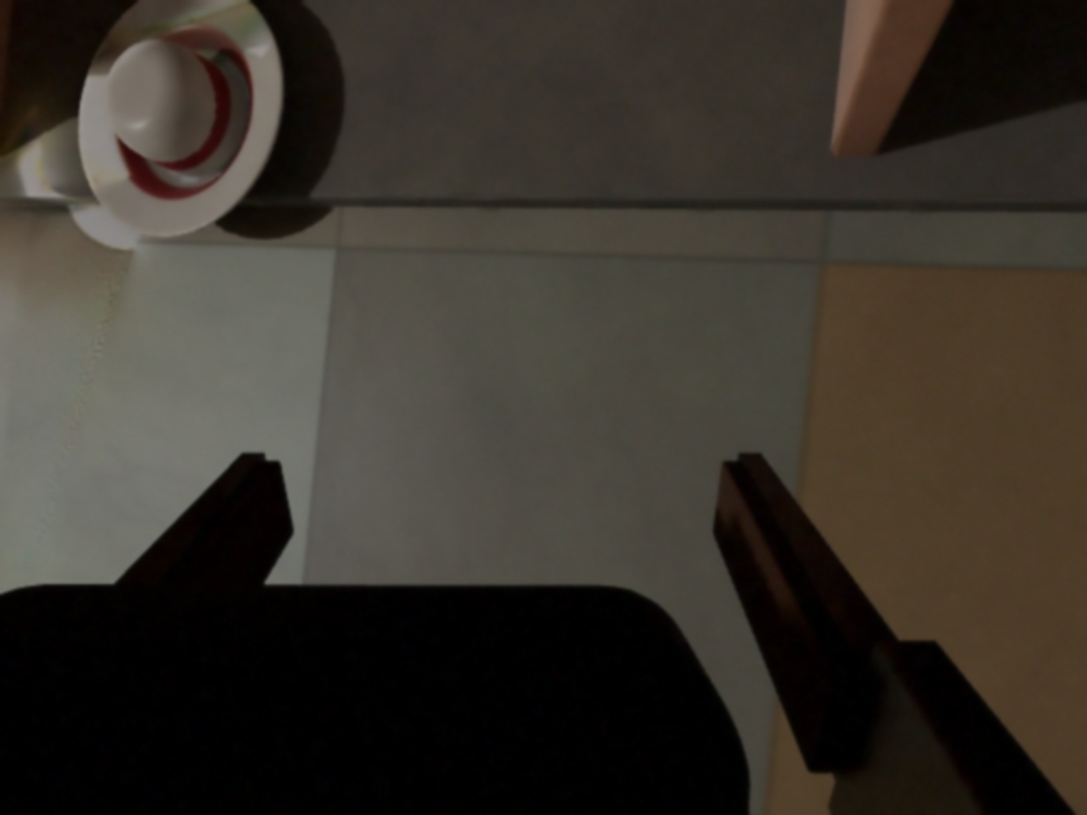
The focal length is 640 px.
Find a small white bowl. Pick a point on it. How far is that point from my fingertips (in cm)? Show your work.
Where the fingertips would meet: pixel (502, 496), depth ≈ 11.1 cm
Small white bowl: pixel (170, 114), depth ≈ 39.3 cm
Ahead = object depth - fingertip depth = 39.3 - 11.1 = 28.2 cm
Right of the fingertips ≈ -22.1 cm
Down from the fingertips ≈ -19.5 cm
Distance = sqrt(ahead^2 + right^2 + down^2) = sqrt(28.2^2 + (-22.1)^2 + (-19.5)^2) = 40.8 cm
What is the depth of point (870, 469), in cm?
33.9
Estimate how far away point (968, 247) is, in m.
0.329
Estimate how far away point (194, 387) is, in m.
0.471
